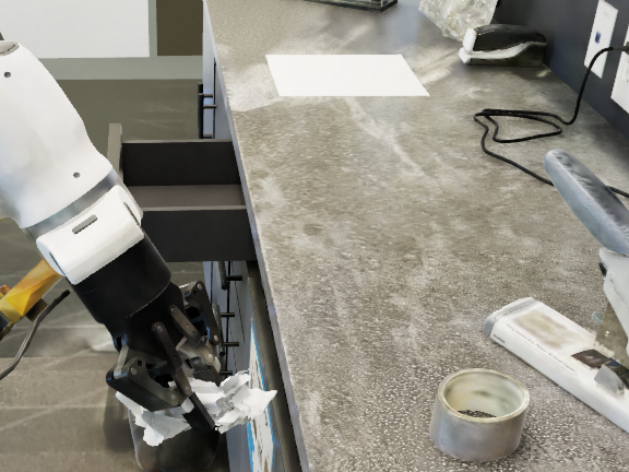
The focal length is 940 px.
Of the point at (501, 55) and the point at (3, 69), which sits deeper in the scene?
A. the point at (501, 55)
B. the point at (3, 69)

A. the point at (501, 55)

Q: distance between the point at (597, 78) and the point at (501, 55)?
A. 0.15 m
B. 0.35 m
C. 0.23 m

C. 0.23 m

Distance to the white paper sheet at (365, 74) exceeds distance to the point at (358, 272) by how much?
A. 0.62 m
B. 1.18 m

A. 0.62 m

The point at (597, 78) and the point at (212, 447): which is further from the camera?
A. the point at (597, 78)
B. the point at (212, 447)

B. the point at (212, 447)

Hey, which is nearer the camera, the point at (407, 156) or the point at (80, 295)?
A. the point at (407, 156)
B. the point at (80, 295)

B. the point at (80, 295)

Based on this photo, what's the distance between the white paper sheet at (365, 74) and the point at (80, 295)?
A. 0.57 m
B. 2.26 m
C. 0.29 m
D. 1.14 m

D. 1.14 m

